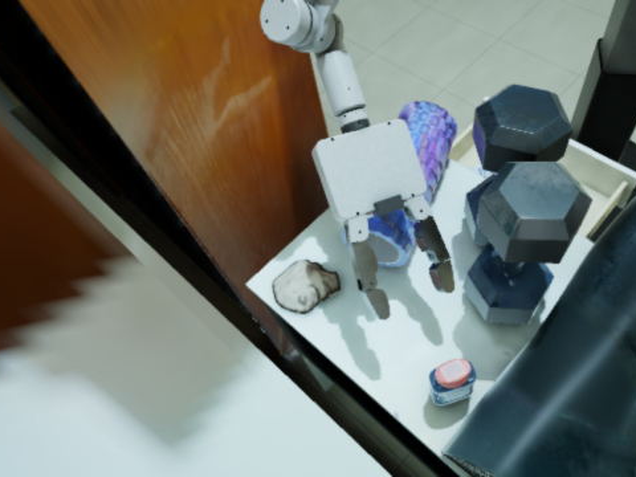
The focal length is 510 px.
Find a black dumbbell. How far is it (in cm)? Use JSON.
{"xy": [512, 286], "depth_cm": 85.5}
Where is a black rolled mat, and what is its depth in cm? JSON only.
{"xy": [587, 371], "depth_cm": 73.8}
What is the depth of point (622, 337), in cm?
76.0
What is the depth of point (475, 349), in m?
0.909
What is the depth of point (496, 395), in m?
0.776
